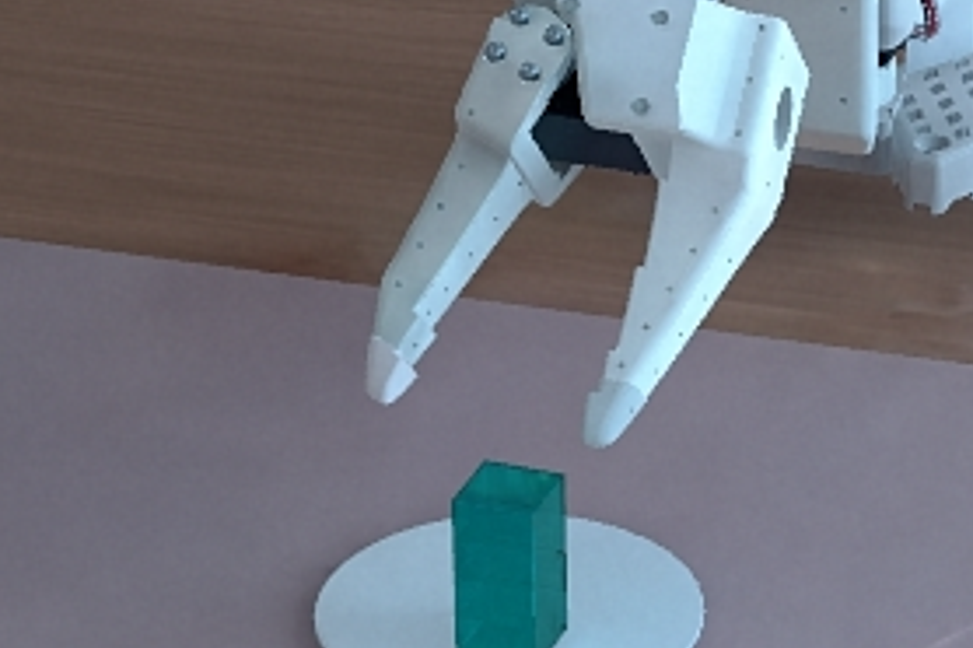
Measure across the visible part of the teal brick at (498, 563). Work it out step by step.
Physical span ~ 2.7 cm
Endpoints: (451, 563), (567, 563)
Apparent span = 567 - 451 = 116 px
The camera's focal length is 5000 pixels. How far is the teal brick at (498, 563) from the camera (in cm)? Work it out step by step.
Depth = focal length * physical span / apparent span = 5000 * 2.7 / 116 = 116.4 cm
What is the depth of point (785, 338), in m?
1.274
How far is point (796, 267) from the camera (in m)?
1.309
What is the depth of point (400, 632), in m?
1.138
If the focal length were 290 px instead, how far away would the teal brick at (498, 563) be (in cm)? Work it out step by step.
Depth = focal length * physical span / apparent span = 290 * 2.7 / 116 = 6.8 cm
